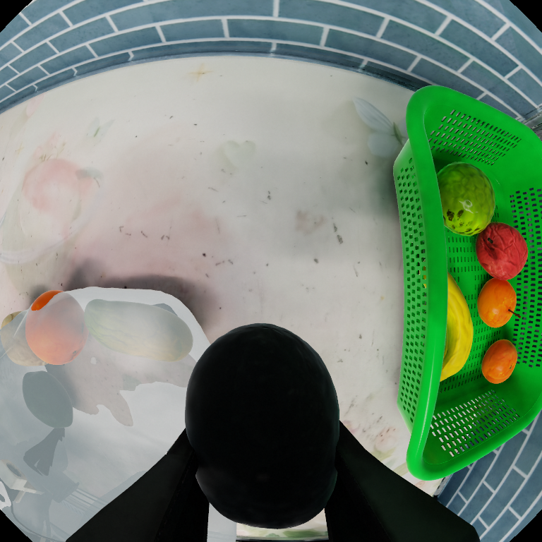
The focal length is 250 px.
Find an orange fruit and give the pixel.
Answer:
(493, 370)

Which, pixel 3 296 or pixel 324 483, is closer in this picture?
pixel 324 483

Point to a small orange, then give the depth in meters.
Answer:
[500,312], 0.200 meters

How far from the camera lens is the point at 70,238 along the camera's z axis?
0.23 m

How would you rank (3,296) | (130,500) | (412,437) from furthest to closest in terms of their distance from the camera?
(3,296)
(412,437)
(130,500)

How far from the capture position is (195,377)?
6.6 cm

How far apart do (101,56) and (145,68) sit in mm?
112

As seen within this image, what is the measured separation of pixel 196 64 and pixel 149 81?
0.07m

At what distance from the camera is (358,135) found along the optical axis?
9.23 inches

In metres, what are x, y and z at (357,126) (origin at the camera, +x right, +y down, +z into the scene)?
(0.097, -0.161, 0.234)

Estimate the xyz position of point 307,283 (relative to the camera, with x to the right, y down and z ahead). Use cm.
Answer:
(3.5, 1.2, 23.5)

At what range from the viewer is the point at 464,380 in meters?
0.24

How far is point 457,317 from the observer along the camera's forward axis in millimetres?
199

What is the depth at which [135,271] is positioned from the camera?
0.754 ft

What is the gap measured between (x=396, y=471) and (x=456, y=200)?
14.07 inches

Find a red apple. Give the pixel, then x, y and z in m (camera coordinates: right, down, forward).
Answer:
(508, 260), at (0.254, -0.012, 0.180)

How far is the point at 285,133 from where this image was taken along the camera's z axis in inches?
9.15

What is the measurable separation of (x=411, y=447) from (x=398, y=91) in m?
0.39

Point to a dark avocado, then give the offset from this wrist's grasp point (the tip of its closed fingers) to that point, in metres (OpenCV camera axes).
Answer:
[236,428], offset (-0.006, -0.021, -0.037)

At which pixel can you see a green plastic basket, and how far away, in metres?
(421, 113), 0.135 metres

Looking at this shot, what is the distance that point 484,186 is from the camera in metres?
0.16

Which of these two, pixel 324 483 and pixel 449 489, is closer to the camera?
pixel 324 483
